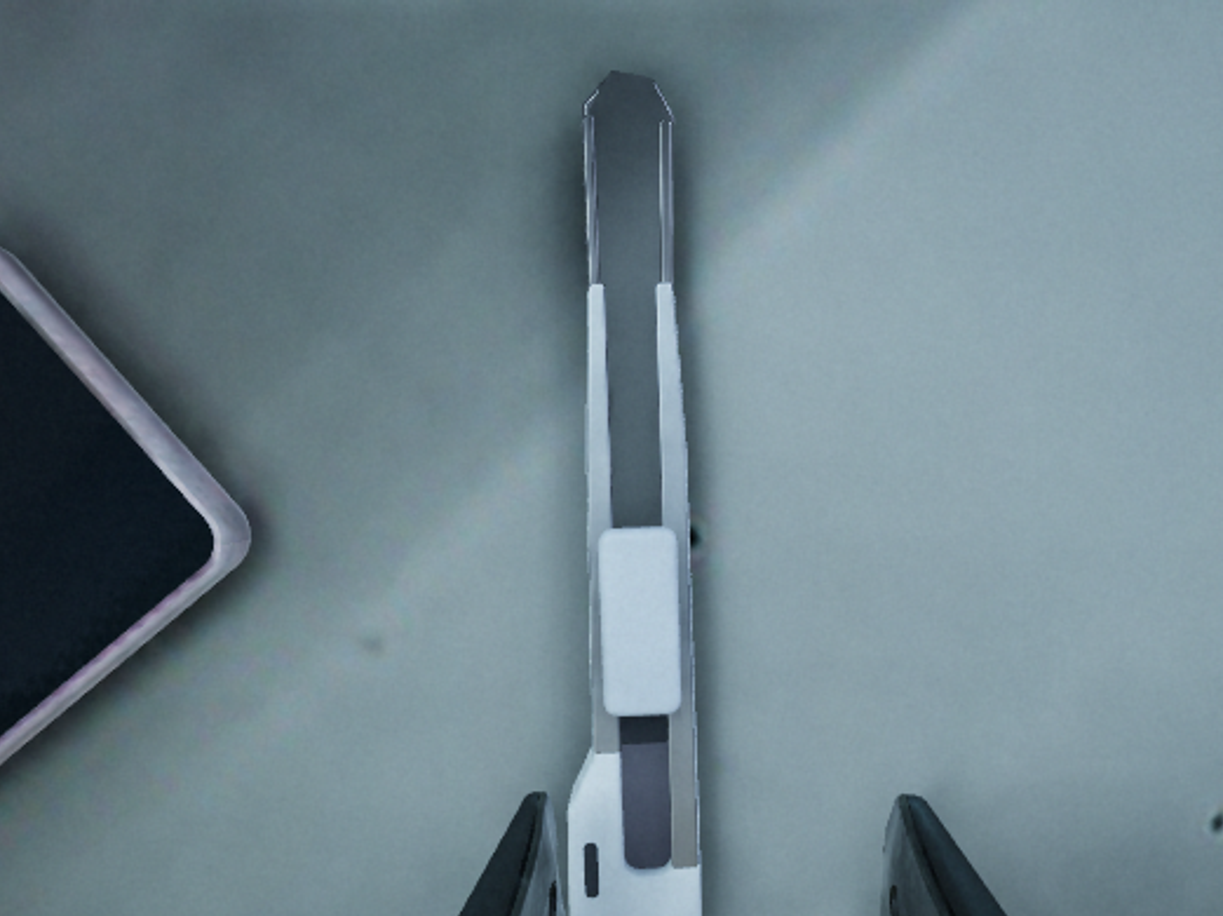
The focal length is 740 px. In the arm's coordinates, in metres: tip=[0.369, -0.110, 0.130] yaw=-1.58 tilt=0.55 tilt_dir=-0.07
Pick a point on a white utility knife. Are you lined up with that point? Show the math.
White utility knife: at (616, 886)
Spot straight below the gripper: (703, 736)
Error right in the picture ≈ -0.017 m
Error up in the picture ≈ -0.024 m
Picture right, in the arm's axes = (cos(yaw), sin(yaw)) = (cos(-1.58), sin(-1.58)) = (-0.009, -1.000)
Picture up, in the arm's axes = (-sin(yaw), cos(yaw)) = (1.000, -0.009)
Move = error right * picture right + error up * picture up = -0.017 * (-0.009, -1.000) + (-0.024) * (1.000, -0.009) = (-0.024, 0.017) m
New position = tip + move = (0.369, -0.110) + (-0.024, 0.017) = (0.345, -0.093) m
Distance to move = sqrt((-0.024)^2 + 0.017^2) = 0.029 m
Lined up (within 0.02 m)? 0.029 >= 0.02, so no
